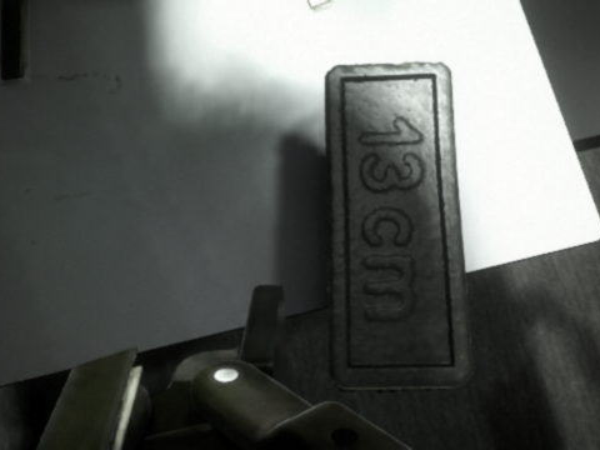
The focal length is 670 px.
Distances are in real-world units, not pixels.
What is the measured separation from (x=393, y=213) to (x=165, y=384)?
1.063 meters

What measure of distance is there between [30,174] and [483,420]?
3.434 feet

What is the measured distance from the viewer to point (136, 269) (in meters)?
0.279

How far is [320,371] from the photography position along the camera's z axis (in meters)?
1.218

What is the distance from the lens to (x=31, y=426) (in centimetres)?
122.6

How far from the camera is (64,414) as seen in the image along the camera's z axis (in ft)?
0.325

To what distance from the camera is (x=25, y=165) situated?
0.967 feet

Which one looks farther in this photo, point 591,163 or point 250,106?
point 591,163

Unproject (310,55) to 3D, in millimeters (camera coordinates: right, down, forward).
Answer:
(5, -76, 301)

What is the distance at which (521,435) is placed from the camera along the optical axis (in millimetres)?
1158

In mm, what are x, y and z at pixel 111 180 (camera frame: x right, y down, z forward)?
(-81, -19, 290)

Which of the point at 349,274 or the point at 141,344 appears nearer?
the point at 349,274

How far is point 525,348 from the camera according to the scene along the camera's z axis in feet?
3.948

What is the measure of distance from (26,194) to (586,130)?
0.272m

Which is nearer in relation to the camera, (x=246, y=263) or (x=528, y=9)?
(x=246, y=263)

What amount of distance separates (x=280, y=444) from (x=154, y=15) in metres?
0.262

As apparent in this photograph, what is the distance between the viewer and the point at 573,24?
360 mm
